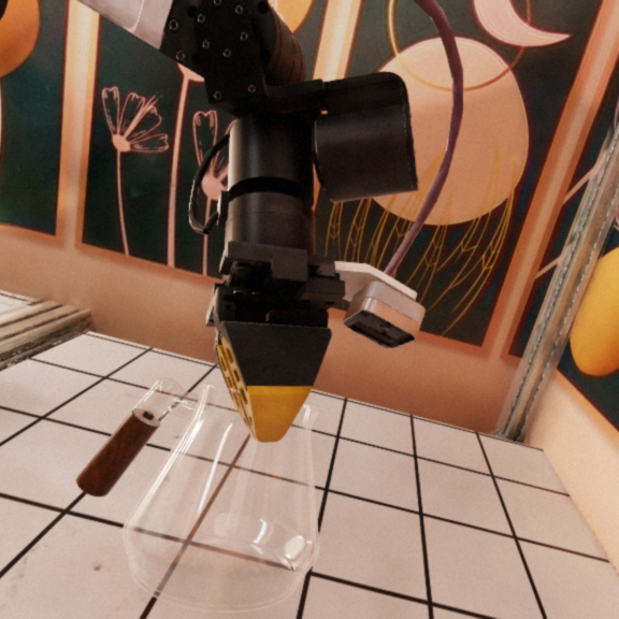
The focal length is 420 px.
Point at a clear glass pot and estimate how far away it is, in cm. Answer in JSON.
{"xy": [252, 517], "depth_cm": 22.1}
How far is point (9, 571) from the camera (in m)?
0.285
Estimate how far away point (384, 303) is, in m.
0.264
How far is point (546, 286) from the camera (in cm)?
65.5
